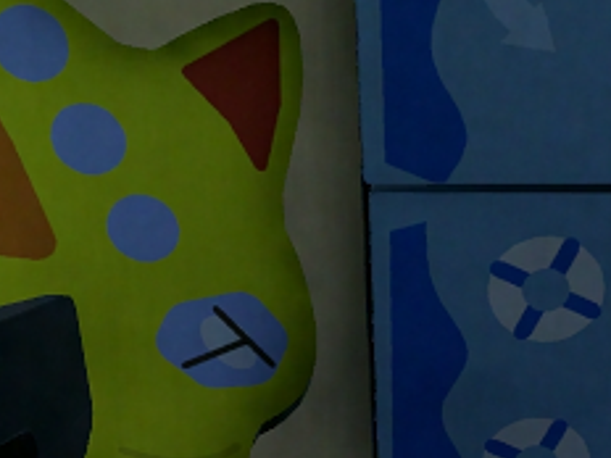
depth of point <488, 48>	4.5in
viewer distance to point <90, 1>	4.9in
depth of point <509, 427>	5.2in
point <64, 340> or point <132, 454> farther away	Point <132, 454>
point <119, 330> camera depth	5.6in
